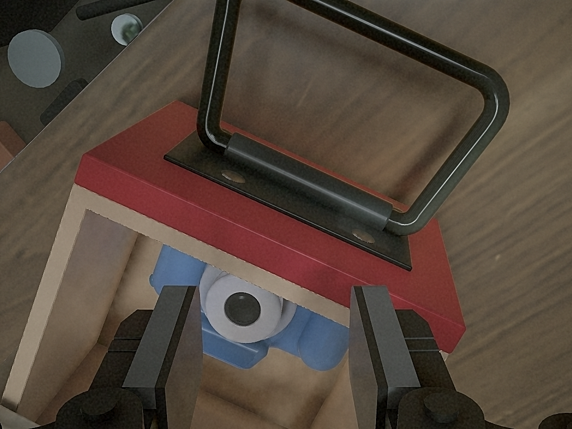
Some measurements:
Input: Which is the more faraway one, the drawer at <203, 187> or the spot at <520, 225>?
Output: The spot at <520, 225>
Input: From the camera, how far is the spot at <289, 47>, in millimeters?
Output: 253 mm
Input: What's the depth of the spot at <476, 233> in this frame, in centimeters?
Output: 27.0 cm
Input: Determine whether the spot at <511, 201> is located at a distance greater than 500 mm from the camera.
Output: No
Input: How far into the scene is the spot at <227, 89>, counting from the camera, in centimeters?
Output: 26.3 cm
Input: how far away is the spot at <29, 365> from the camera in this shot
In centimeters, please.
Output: 20.5 cm
